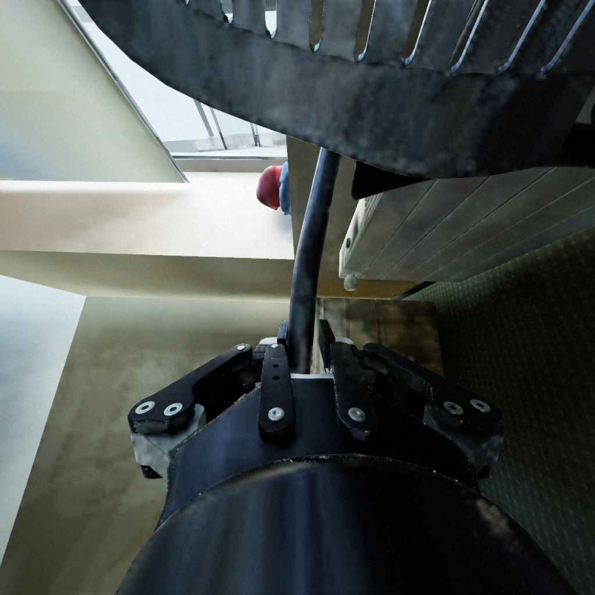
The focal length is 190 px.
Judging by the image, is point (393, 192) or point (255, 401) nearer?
point (255, 401)

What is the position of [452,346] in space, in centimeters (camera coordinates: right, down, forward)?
(73.9, 23.4, 90.5)

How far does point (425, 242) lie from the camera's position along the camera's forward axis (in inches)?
18.54

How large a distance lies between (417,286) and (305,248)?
3.914ft

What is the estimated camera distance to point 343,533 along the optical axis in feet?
0.06

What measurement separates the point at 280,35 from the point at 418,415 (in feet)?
0.69

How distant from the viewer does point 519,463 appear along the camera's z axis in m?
0.62

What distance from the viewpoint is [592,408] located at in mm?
467

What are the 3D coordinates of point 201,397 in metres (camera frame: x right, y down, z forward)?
(-0.046, 0.048, 0.091)

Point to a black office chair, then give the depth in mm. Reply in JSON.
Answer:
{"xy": [195, 49], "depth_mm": 117}

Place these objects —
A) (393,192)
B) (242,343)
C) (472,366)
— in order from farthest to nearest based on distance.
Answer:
(242,343)
(472,366)
(393,192)

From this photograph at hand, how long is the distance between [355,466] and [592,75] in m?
0.22

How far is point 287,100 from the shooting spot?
0.12 m

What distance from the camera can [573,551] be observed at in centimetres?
49.2

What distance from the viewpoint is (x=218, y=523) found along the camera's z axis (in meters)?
0.02

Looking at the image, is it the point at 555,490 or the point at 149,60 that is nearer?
the point at 149,60

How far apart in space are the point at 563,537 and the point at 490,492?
212 mm

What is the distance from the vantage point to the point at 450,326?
923 millimetres

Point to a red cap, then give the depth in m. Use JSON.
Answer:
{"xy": [269, 197], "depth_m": 0.762}
